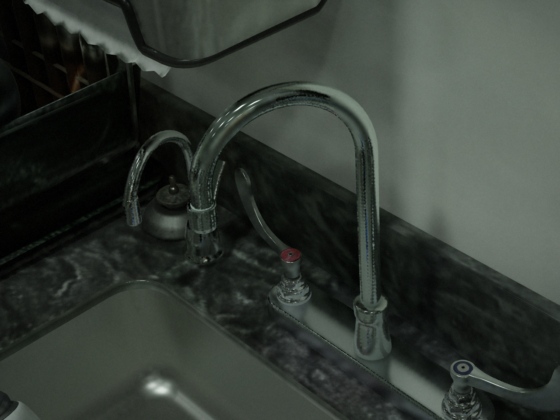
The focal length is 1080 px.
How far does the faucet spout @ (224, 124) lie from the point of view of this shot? The depth is 76.1 cm.
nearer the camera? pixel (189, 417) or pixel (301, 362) The nearer one is pixel (301, 362).
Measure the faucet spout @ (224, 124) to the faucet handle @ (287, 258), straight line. roughly 24.5 cm
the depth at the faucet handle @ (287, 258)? Around 97.8 cm.
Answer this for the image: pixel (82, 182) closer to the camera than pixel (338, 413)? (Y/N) N
